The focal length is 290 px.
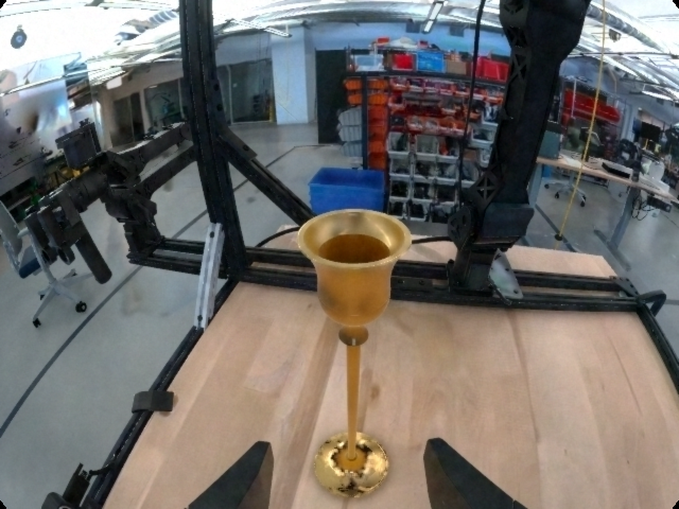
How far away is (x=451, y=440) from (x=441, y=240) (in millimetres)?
282

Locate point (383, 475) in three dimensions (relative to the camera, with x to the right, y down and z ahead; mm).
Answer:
(39, 196, 201)

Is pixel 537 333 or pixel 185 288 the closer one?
pixel 537 333

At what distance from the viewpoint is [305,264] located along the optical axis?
471mm

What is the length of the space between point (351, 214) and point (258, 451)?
0.079 meters

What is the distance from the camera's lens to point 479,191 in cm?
30.5

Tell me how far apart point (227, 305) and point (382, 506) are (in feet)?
1.083

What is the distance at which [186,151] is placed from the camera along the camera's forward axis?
554mm

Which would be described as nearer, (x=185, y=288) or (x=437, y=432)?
(x=437, y=432)

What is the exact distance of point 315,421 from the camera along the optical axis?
0.841 ft

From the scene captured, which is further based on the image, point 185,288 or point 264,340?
point 185,288

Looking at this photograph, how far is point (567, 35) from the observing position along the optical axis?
5.77 inches

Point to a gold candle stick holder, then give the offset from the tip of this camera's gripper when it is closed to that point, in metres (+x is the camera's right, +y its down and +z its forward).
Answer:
[349, 278], offset (0.000, -0.056, 0.000)

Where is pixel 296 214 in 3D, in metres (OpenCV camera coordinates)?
(-0.055, -0.051, 0.364)

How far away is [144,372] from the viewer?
115.4 centimetres

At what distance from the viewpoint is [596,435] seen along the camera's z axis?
186 millimetres

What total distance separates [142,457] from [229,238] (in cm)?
31.9

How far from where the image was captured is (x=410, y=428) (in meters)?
0.244
